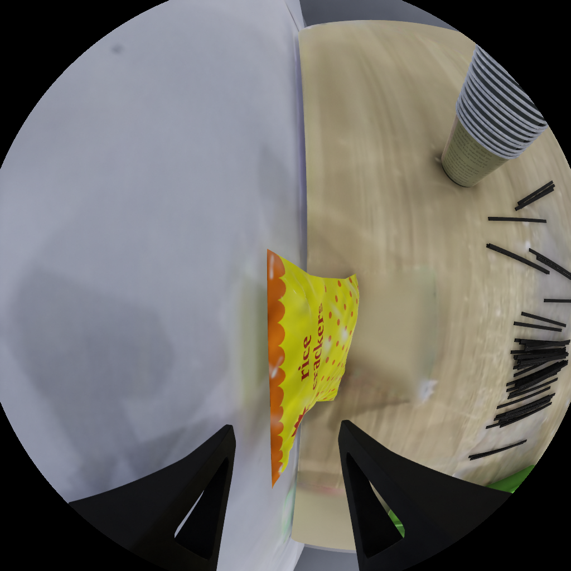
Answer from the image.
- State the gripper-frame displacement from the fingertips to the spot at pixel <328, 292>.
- right: 1.1 inches / up: 2.0 inches / forward: 2.8 inches
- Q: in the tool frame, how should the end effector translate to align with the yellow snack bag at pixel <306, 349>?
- right: 0.4 inches / up: 1.0 inches
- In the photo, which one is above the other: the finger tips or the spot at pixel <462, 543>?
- the finger tips
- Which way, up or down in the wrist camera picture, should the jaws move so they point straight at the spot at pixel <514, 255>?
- up
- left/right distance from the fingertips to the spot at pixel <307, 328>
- right: 0.4 inches
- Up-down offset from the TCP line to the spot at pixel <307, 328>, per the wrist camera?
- up: 1.5 inches
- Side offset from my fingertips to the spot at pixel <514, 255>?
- right: 10.3 inches
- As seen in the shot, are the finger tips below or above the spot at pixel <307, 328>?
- below
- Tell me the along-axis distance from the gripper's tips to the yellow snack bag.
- 1.5 inches
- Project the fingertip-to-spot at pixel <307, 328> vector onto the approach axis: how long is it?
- 1.5 inches
